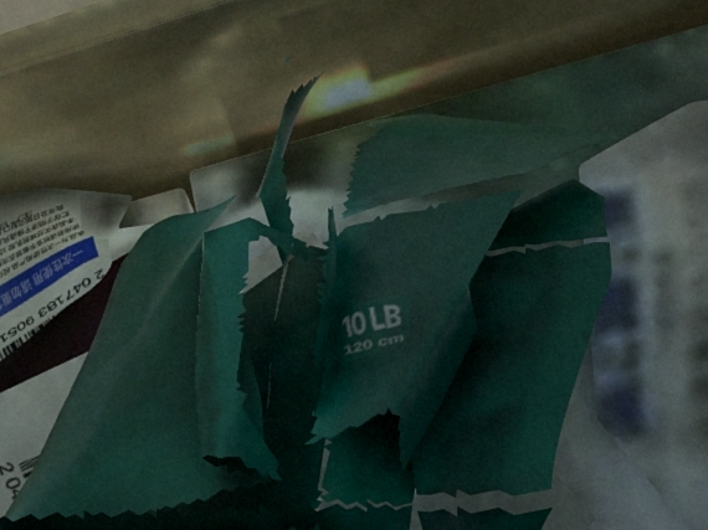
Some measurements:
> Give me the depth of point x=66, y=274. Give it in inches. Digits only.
13
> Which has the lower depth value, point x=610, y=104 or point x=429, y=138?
point x=429, y=138
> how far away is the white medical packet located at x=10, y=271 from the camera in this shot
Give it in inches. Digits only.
13
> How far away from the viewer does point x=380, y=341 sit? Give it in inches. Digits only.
8
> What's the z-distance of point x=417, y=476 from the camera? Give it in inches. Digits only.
7
